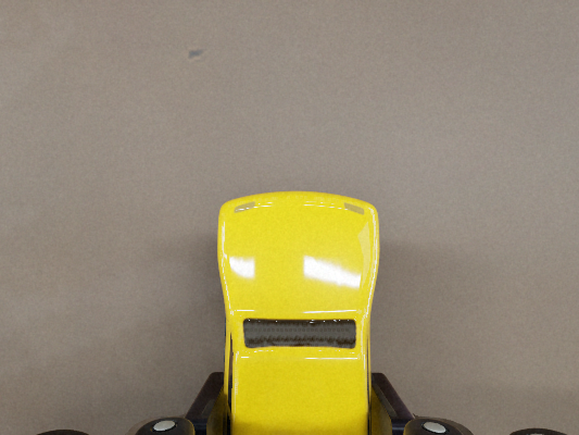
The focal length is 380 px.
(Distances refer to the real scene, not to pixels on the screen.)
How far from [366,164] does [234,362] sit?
11.7 centimetres

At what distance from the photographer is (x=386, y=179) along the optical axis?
180 millimetres

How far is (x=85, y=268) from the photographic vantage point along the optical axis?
0.173 metres

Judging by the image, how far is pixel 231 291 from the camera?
10.2 cm

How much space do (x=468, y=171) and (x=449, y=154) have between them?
12 millimetres

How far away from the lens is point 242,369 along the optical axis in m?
0.090

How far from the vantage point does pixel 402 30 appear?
18.5 centimetres

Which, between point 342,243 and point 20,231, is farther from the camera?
point 20,231

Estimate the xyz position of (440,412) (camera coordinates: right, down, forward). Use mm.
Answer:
(69, 88, 173)

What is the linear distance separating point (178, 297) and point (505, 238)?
15.4 centimetres

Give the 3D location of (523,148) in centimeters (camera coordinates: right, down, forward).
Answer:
(11.2, -3.3, 18.2)

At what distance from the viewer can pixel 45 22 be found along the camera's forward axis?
0.180m

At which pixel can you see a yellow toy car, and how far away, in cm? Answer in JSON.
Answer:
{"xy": [297, 256], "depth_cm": 10.2}

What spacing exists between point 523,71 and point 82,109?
0.691 feet

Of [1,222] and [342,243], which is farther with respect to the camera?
[1,222]

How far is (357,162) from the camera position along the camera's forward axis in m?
0.180

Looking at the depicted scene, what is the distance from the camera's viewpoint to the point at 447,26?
185 mm
